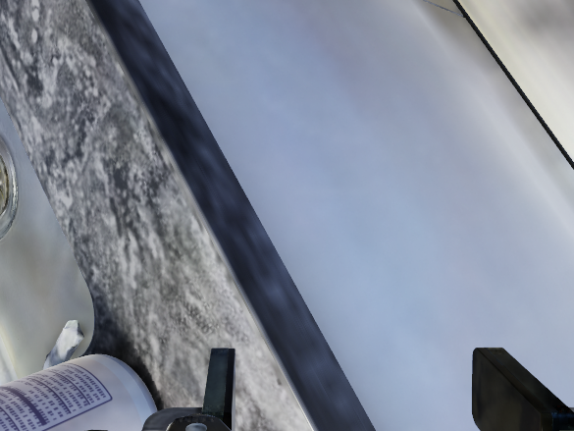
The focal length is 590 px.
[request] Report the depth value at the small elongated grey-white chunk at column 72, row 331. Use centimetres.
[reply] 53.4 centimetres
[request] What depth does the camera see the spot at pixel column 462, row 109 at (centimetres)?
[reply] 68.8 centimetres
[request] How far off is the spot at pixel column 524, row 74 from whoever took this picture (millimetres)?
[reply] 970 millimetres
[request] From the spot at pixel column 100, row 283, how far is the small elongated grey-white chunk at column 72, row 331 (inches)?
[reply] 11.0 inches
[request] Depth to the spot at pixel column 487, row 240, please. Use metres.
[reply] 0.519 metres
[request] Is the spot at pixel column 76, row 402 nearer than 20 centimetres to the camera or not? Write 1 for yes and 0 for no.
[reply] 0
